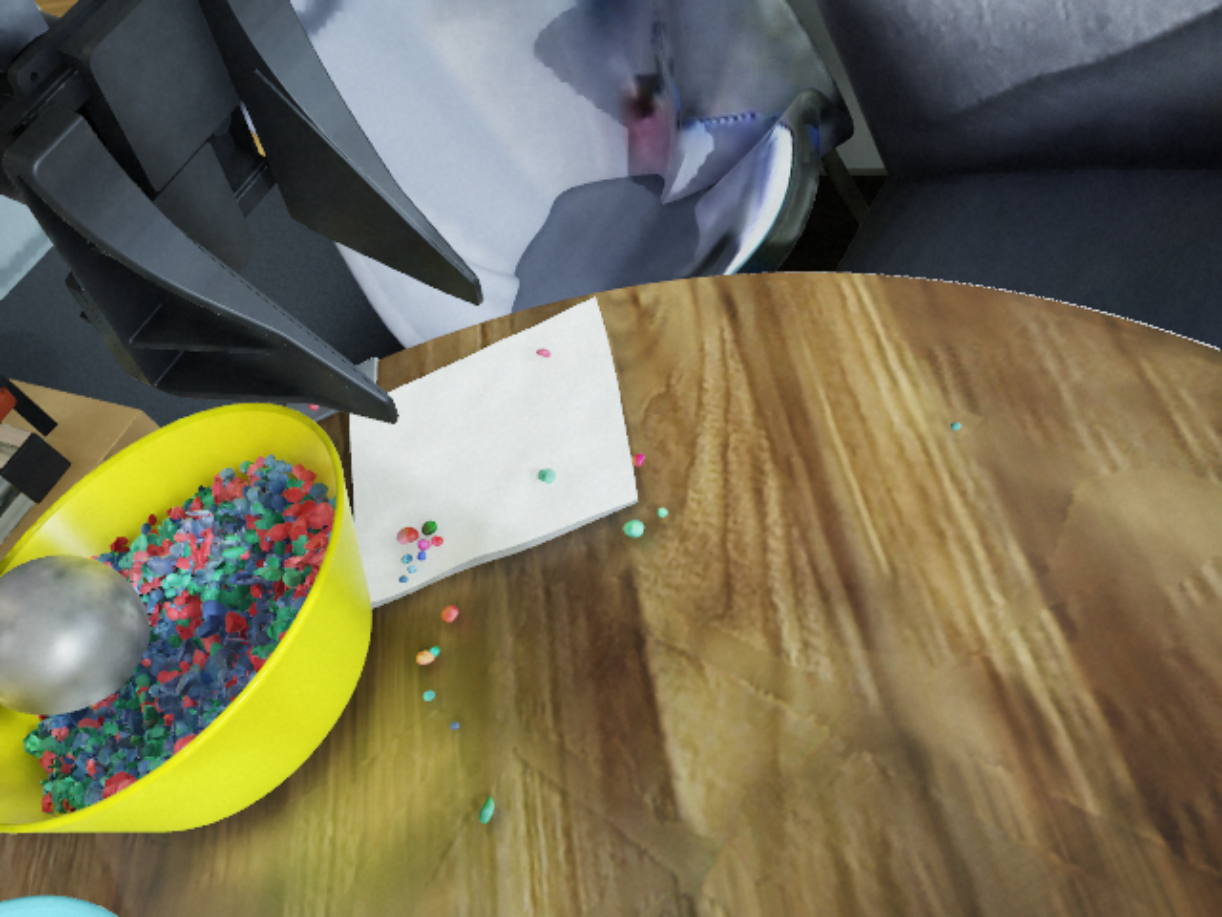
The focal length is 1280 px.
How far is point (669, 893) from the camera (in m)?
0.360
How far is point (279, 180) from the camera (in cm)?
41.2
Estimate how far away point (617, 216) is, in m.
1.977
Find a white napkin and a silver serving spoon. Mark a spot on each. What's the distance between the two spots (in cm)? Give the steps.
White napkin: pixel (524, 411), depth ≈ 52.2 cm
Silver serving spoon: pixel (56, 625), depth ≈ 45.0 cm
Offset across the image ≈ 17.8 cm
Depth offset = 52.2 − 45.0 = 7.2 cm
Total distance = √(offset across the image² + depth offset²) = √(17.8² + 7.2²) = 19.2 cm
